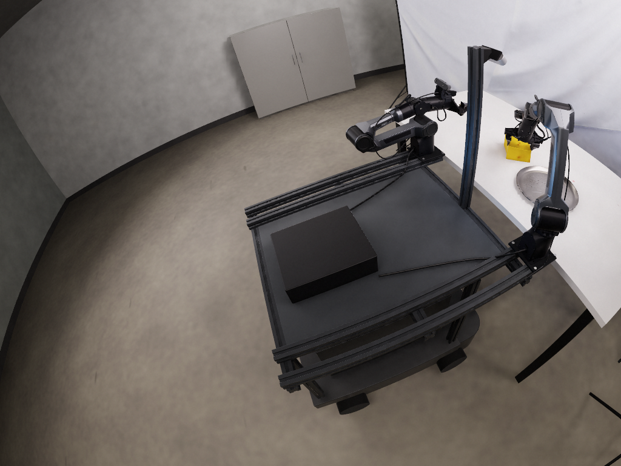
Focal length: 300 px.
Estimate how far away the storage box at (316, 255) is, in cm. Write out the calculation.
Physical size ≈ 25.9 cm
Edges: (279, 269), (366, 237)
Size in the image = √((366 - 279)² + (269 - 237)²) = 93 px
Depth = focal length · physical size / size in the image = 300 · 25.9 / 93 = 83.5 cm
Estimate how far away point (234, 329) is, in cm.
163.5
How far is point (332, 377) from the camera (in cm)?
109.1
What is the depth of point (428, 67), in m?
2.30
